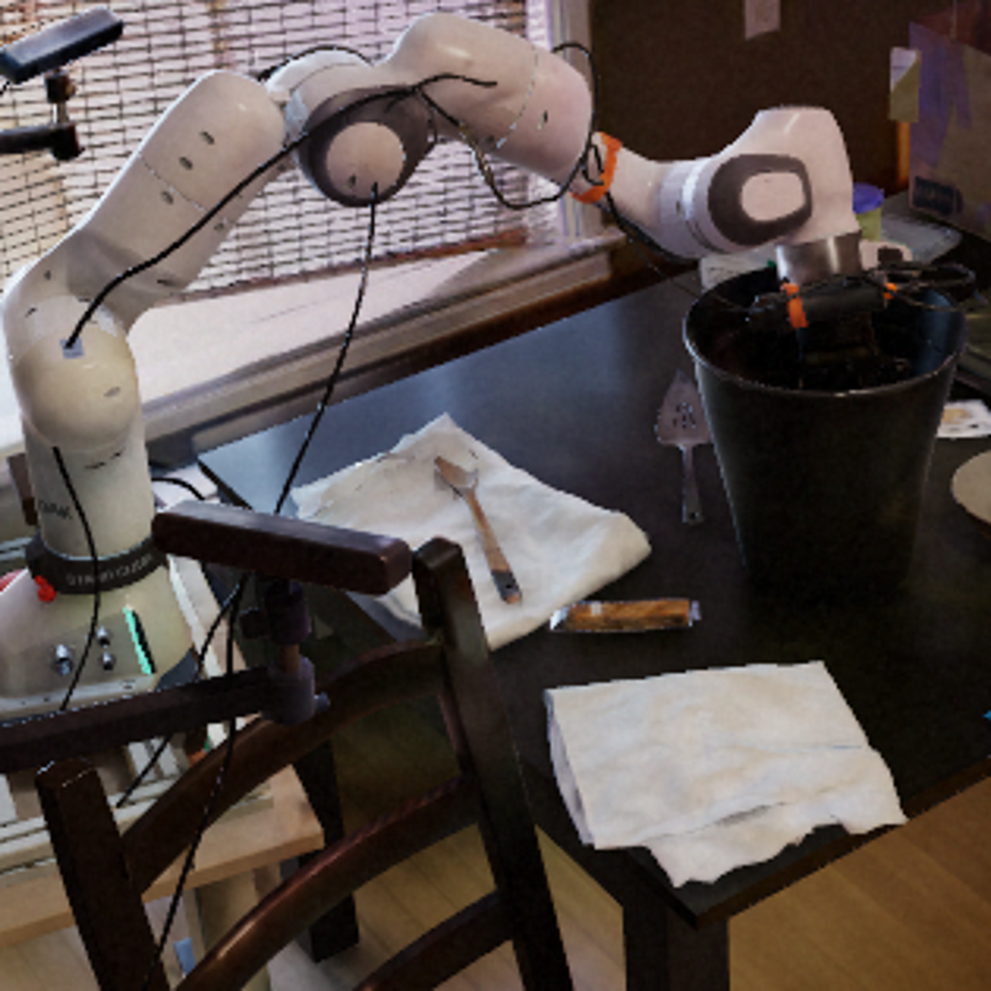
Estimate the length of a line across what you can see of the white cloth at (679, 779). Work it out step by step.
Physical span ≈ 28.3 cm
Endpoints: (563, 794), (877, 754)
Apparent span = √((877 − 563)² + (794 − 754)²) = 317 px
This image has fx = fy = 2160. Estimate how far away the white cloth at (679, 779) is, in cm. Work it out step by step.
Distance = focal length × physical span ÷ apparent span = 2160 × 28.3 ÷ 317 = 192.8 cm
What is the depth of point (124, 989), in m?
1.61
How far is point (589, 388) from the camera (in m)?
2.58
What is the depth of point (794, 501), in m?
2.10
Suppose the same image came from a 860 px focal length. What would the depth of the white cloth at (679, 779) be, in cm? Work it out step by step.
Distance = focal length × physical span ÷ apparent span = 860 × 28.3 ÷ 317 = 76.8 cm
